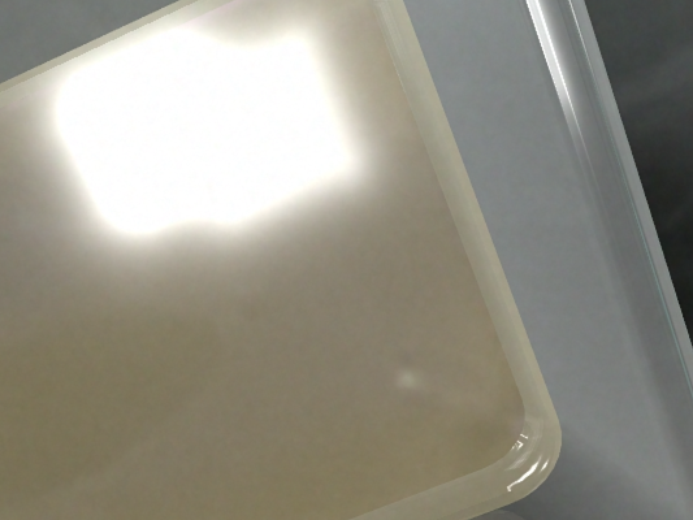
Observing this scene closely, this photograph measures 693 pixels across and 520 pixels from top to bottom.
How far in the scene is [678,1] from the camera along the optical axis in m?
0.148

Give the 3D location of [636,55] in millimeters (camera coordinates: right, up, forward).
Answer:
(43, 30, 150)

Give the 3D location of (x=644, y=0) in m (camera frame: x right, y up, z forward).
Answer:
(0.043, 0.038, 0.148)

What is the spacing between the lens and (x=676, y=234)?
15.8 cm

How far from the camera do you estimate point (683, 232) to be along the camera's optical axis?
158 millimetres

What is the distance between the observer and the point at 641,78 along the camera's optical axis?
151 millimetres

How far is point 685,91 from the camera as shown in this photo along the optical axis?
15.2cm

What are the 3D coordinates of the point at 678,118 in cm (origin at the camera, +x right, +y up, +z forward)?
(5.0, 2.1, 15.3)

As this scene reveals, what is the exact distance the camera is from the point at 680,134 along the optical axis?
153mm

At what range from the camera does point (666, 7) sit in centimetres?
14.8

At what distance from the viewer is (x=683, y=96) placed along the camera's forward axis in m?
0.152

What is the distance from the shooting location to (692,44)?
150 millimetres
